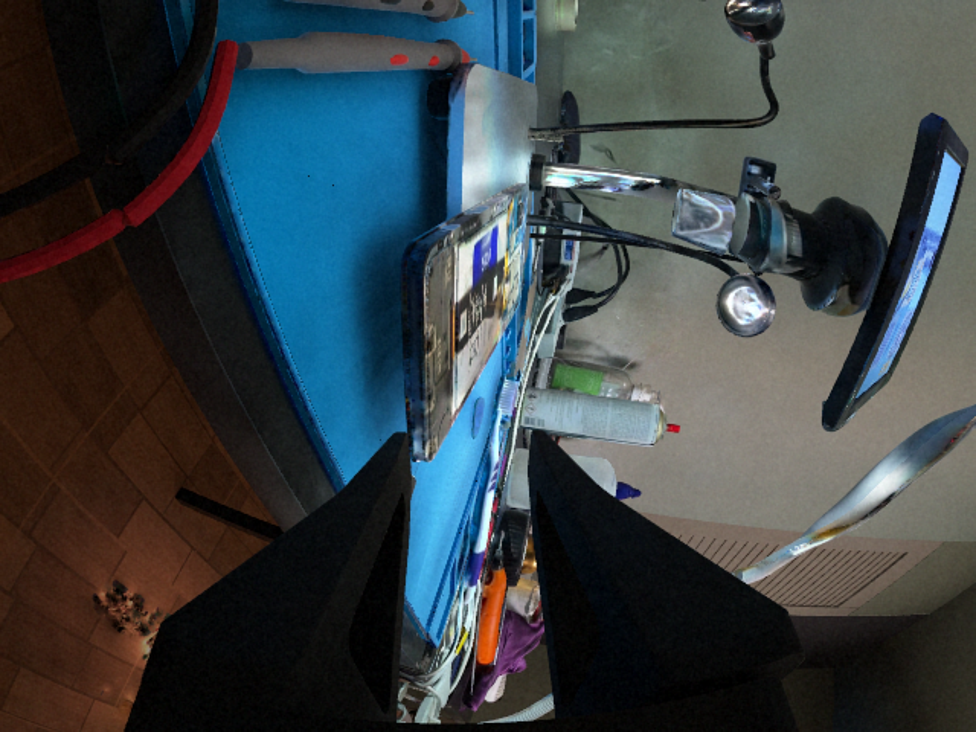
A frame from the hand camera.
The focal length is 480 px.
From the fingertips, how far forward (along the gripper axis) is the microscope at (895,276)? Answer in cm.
7.5 cm.
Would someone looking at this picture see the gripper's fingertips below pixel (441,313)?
Yes.
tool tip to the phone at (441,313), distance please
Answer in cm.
4.5 cm.
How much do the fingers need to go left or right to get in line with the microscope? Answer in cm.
20.8 cm to the right.
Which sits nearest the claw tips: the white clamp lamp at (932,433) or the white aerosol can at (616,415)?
The white clamp lamp.
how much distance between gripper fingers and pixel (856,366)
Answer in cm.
22.0 cm.
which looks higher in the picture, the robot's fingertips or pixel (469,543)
The robot's fingertips.
